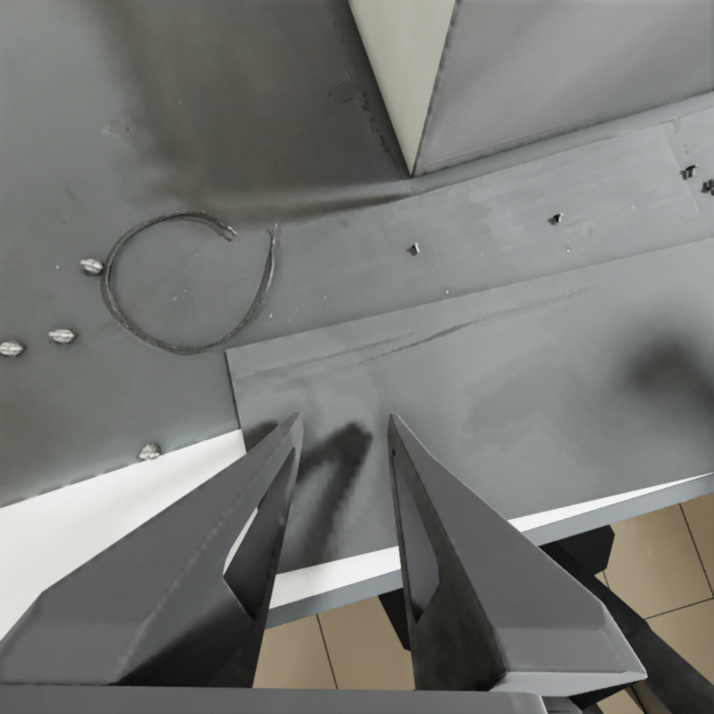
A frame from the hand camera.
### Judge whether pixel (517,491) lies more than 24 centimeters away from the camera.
no

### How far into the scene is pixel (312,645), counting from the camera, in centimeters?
Maybe 81.2 centimeters.

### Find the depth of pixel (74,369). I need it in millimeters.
Looks like 126 millimeters.

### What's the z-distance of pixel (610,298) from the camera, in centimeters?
Estimated at 12.3 centimeters.

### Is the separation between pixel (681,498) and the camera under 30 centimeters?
yes

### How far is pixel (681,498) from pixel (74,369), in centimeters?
Looks like 32.4 centimeters.

